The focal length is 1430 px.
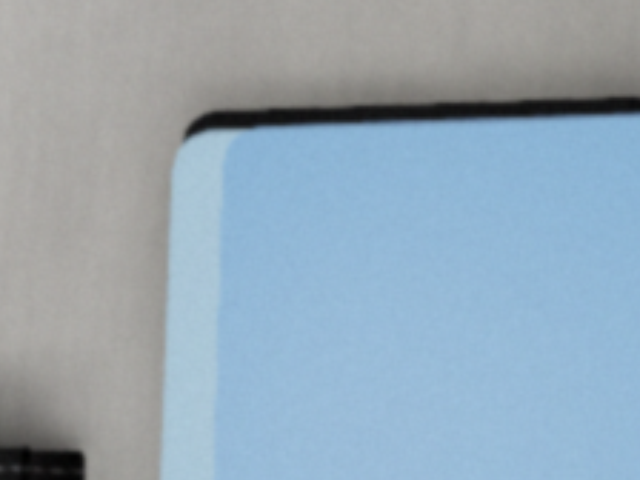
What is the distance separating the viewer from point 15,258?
0.604 feet

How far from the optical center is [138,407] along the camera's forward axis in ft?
0.58

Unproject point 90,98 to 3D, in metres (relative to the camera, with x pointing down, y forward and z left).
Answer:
(-0.018, 0.186, 0.029)

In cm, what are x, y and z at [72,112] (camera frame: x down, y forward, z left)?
(-1.6, 18.6, 3.1)

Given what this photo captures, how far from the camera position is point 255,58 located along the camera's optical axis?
0.18 meters

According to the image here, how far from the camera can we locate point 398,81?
0.18m

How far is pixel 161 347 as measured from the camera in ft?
0.58

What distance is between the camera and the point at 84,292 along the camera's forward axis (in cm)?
18.1

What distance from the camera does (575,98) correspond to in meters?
0.17

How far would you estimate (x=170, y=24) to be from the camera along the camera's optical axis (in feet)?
0.61

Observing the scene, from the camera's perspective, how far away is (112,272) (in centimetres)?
18.1

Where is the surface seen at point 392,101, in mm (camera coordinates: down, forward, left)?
(-17, 178, -9)
